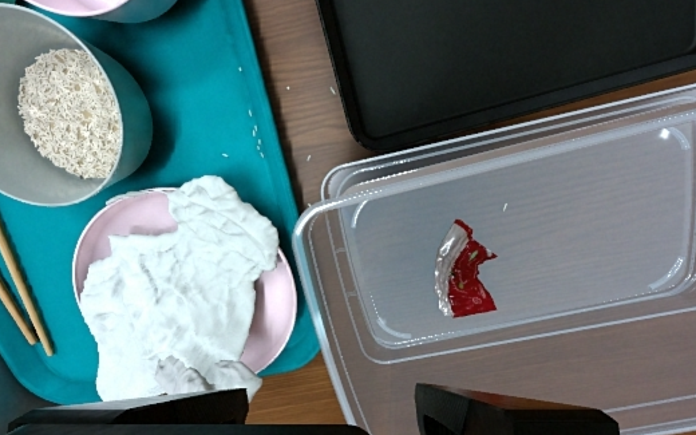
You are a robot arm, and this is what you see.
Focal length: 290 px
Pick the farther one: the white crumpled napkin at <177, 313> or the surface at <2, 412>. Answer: My answer is the surface at <2, 412>.
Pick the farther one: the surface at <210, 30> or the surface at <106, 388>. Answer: My answer is the surface at <106, 388>.
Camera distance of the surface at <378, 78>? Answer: 21.7 cm, roughly.
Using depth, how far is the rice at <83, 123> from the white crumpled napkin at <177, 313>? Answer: I'd say 16.0 cm.
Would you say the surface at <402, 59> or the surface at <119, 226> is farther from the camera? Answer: The surface at <119, 226> is the farther one.
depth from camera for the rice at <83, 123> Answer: Depth: 21.9 cm.
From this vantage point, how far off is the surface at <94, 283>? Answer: The camera is 24.1 cm from the surface at <94, 283>.
